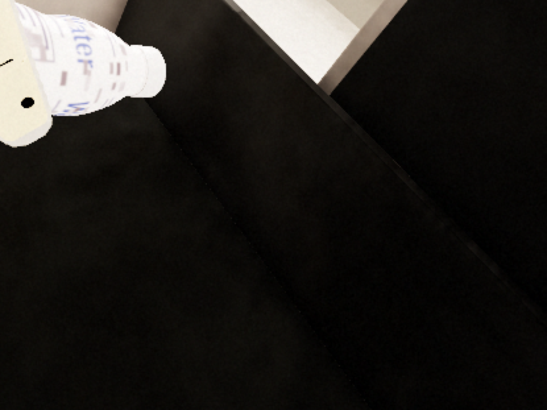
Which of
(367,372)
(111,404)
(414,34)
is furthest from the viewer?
(367,372)

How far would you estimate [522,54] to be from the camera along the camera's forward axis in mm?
218

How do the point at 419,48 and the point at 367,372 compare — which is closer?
the point at 419,48

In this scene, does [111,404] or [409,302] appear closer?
[111,404]

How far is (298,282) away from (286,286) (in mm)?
10

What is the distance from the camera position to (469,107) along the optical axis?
23.6 centimetres

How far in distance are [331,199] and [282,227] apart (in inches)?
1.56

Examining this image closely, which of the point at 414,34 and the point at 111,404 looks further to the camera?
the point at 414,34

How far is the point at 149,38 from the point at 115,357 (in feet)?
0.750

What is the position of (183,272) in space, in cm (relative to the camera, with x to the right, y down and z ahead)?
(-5.2, 3.7, 25.2)

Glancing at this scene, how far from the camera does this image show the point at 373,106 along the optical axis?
0.863ft

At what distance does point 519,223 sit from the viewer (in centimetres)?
23.7

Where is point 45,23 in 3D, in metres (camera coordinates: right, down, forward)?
(-0.116, -0.093, 0.202)

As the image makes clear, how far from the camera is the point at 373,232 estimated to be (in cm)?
24.8

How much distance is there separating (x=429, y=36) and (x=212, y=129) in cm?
14.0

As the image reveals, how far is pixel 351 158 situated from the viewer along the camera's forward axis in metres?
0.245

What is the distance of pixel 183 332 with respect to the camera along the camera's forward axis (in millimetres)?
229

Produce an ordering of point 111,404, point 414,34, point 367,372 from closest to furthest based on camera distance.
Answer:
1. point 111,404
2. point 414,34
3. point 367,372

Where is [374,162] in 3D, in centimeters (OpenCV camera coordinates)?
(5.0, -2.3, 23.8)

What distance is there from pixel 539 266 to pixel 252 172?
153mm

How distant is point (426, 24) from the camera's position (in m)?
0.237

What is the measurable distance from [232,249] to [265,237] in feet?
0.074

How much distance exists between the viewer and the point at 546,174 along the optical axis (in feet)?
0.742
